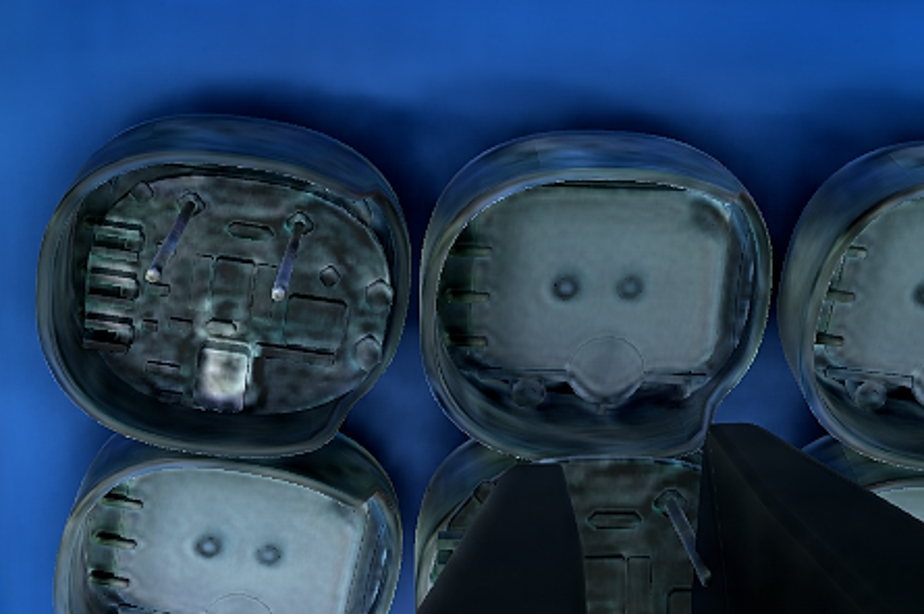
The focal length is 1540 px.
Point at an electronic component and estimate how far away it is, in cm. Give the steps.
Position in the image: (241, 320)
Edge pixels: (87, 272), (388, 315)
Size in the image = √((388 − 87)² + (315 − 272)²) = 304 px
True size ≈ 2.4 cm
Depth = focal length × true size ÷ size in the image = 1540 × 2.4 ÷ 304 = 12.2 cm
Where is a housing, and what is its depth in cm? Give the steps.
Position in the image: (580, 295)
Edge pixels: (419, 295), (770, 295)
Size in the image = 770 − 419 = 351 px
True size ≈ 2.9 cm
Depth = focal length × true size ÷ size in the image = 1540 × 2.9 ÷ 351 = 12.7 cm
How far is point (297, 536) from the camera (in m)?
0.13
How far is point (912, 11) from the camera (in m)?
0.12
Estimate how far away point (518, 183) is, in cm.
11.4
